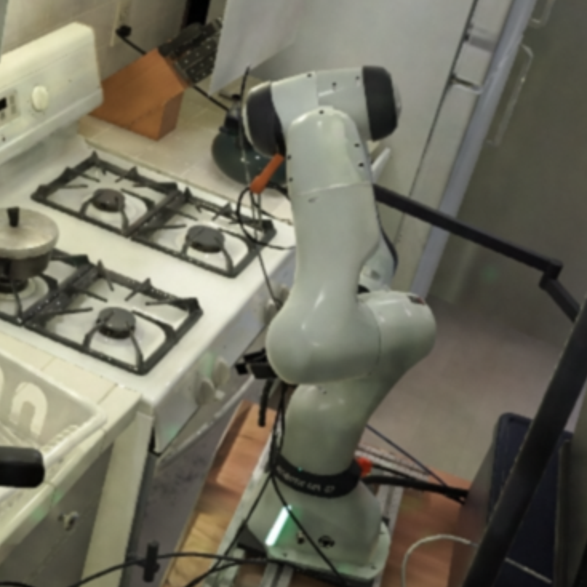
Question: the depth at the spot at (211, 211)? Give it in m.
Answer: ~2.49 m.

Question: Range to the spot at (435, 122)? Give it in m.
Answer: ~3.11 m.

Question: what is distance of the burner grate @ (147, 229) to the camera
Give it in m.
Answer: ~2.30 m.

Question: I want to know how far the wooden knife block @ (147, 93) is from the camera. Give it in m.
Answer: ~2.63 m.

Question: For this image, determine the depth of the spot at (323, 253). Give it in m.
Answer: ~1.48 m.

Question: Estimate the distance from the camera to the spot at (392, 419). Give it in m.
Answer: ~3.62 m.

Question: Who's closer to the camera, the spot at (133, 149) or the spot at (168, 525)?
Answer: The spot at (168, 525).

Question: Next, the distance between the spot at (181, 125) and the spot at (211, 211). Give it in m.
Answer: ~0.39 m.

